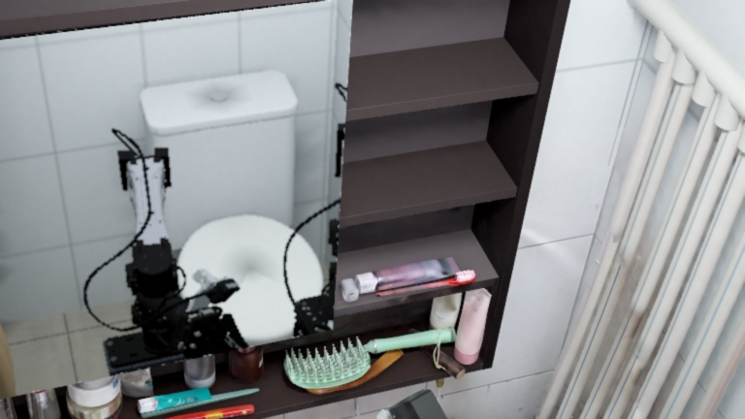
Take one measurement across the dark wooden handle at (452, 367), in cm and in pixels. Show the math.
Actual span: about 4.6 cm
Opposite edges: (438, 356), (462, 375)
Span in pixels = sqrt((462 - 438)^2 + (375 - 356)^2) = 31 px
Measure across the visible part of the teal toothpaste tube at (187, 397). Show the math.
Actual span: about 8.2 cm
Opposite edges: (155, 403), (210, 393)
Span in pixels = sqrt((210 - 155)^2 + (403 - 393)^2) = 56 px
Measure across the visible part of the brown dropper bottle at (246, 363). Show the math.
Actual span: about 4.8 cm
Opposite edges: (229, 365), (262, 363)
Span in pixels = sqrt((262 - 229)^2 + (365 - 363)^2) = 33 px
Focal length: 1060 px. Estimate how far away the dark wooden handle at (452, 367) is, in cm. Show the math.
Depth = focal length * actual span / span in pixels = 1060 * 4.6 / 31 = 157.3 cm
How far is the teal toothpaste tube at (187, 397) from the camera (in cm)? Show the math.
Depth = focal length * actual span / span in pixels = 1060 * 8.2 / 56 = 155.2 cm
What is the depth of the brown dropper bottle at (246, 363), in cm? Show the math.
Depth = focal length * actual span / span in pixels = 1060 * 4.8 / 33 = 154.2 cm
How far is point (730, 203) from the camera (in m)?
1.263
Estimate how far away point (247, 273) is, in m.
1.321
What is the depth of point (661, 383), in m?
1.493
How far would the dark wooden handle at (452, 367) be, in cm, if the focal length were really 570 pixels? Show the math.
Depth = focal length * actual span / span in pixels = 570 * 4.6 / 31 = 84.6 cm
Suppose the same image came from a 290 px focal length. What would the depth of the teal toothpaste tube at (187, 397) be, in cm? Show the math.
Depth = focal length * actual span / span in pixels = 290 * 8.2 / 56 = 42.5 cm
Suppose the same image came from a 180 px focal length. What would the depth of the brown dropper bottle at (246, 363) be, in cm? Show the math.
Depth = focal length * actual span / span in pixels = 180 * 4.8 / 33 = 26.2 cm
